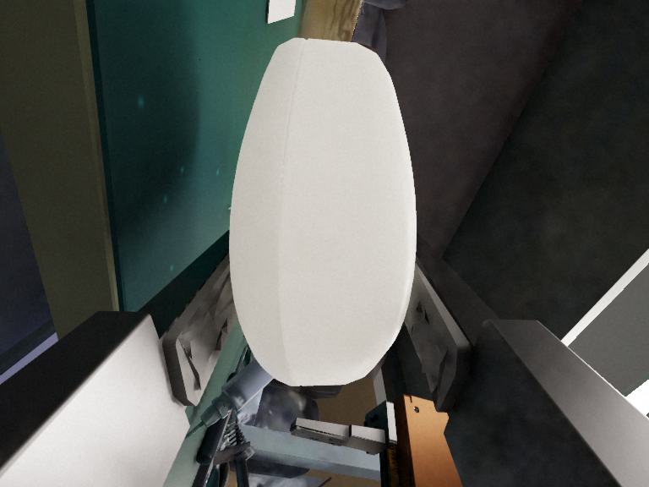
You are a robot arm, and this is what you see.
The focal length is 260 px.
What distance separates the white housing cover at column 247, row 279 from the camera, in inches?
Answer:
1.7 inches
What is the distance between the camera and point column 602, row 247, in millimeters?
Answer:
394 millimeters
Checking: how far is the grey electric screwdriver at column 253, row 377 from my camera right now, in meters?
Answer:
0.299 meters
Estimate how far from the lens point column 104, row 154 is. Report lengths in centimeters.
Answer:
8.1 centimeters
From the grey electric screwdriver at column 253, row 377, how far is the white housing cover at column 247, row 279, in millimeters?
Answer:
303 millimeters
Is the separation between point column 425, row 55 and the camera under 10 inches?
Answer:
No
